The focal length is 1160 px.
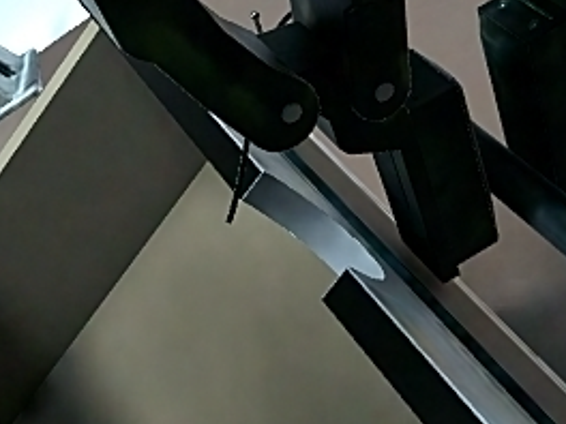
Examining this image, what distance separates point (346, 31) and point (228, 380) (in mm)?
168

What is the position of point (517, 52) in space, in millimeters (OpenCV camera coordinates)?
(47, -32, 242)

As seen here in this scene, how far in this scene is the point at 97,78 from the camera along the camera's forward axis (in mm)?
376

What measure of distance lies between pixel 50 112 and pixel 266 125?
17.5cm

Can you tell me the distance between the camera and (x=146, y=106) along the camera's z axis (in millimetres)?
389

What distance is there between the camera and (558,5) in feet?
0.803

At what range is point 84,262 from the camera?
0.410 meters

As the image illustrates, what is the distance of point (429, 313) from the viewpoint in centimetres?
24.1

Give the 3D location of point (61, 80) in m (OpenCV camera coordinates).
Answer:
(-0.072, -0.043, 0.373)

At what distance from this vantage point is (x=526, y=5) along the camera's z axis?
0.814 ft

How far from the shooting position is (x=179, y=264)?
39.8cm

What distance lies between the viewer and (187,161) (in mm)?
407

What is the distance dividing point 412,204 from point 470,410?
0.225ft

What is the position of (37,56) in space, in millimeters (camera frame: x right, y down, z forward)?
(-174, -111, 818)

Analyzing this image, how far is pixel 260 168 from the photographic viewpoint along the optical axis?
0.260 m

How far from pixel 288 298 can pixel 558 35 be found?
138mm
